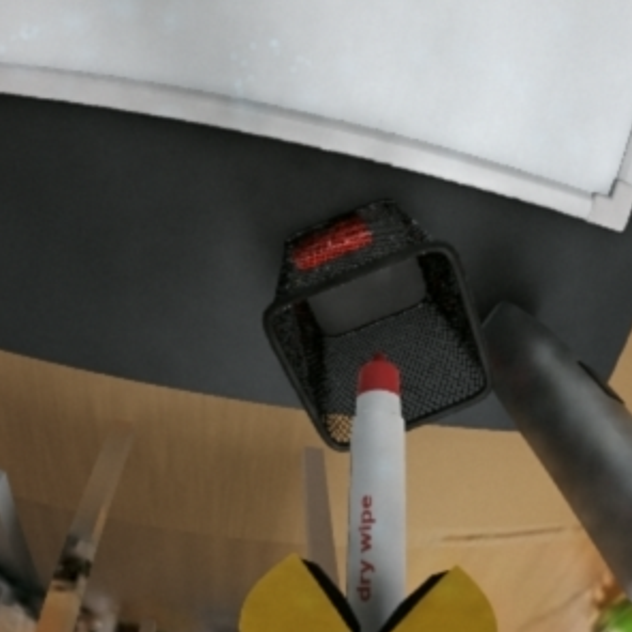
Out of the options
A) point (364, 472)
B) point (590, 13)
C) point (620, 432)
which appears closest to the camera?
point (364, 472)

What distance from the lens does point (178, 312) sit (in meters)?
0.314

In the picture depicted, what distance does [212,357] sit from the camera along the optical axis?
32.8 centimetres

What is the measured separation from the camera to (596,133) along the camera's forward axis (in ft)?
0.863

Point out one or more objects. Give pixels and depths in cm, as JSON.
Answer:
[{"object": "black mesh pen holder", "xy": [366, 297], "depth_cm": 31.1}, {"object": "grey metallic cylinder", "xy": [581, 449], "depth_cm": 19.8}]

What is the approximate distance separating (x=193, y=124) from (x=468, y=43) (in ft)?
0.517

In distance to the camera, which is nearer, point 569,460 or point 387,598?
point 387,598

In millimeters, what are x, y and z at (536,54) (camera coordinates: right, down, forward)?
(121, -148, 243)

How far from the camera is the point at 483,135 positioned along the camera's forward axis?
0.866 feet

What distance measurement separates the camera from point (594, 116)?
258 millimetres

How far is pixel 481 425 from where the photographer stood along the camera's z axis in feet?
1.192

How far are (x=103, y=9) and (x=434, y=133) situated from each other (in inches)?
7.75

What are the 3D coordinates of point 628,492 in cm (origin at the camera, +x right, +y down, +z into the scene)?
(12.0, 7.2, 16.8)

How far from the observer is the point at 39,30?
229 mm

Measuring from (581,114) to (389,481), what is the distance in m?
0.245

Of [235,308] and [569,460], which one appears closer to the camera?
[569,460]

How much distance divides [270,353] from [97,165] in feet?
0.516

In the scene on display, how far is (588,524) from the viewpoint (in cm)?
18.2
